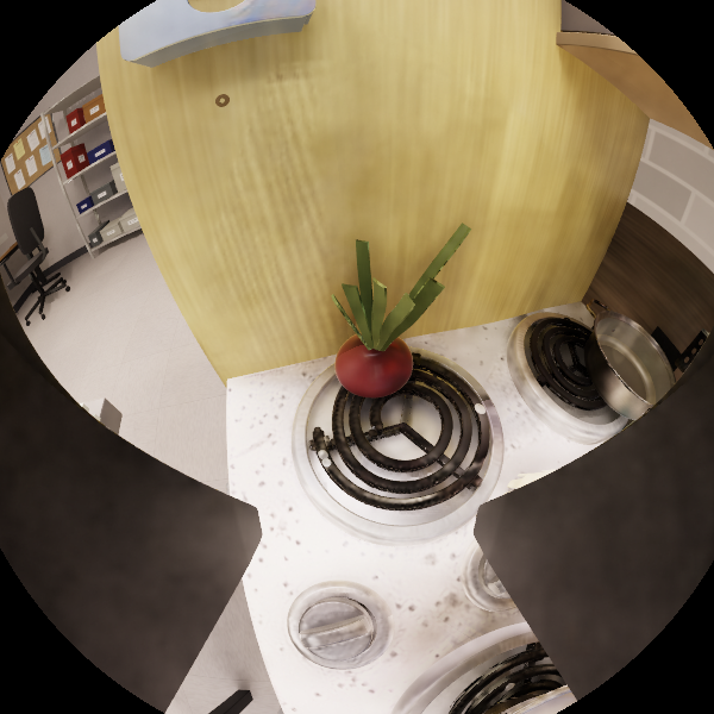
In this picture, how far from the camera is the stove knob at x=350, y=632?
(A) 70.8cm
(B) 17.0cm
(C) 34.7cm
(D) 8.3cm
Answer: D
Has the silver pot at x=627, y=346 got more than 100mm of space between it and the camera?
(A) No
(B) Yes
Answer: B
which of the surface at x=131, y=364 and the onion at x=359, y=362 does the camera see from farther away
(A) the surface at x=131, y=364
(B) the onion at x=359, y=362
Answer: A
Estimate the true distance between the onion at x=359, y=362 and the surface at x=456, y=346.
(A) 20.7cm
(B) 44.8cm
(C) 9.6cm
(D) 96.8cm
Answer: C
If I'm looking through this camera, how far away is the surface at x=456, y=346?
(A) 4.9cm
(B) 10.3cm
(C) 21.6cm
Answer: C
